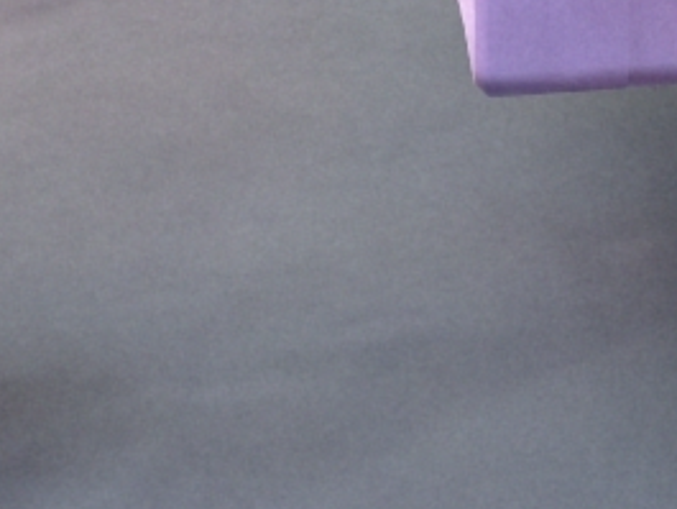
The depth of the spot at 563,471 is 0.244 m.
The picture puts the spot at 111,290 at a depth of 0.300 m.
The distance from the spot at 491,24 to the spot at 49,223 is 0.172 m.
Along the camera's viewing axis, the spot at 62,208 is 0.328 m out.
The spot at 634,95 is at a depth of 0.358 m.
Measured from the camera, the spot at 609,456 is 0.247 m away.
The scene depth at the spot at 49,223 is 0.323 m.
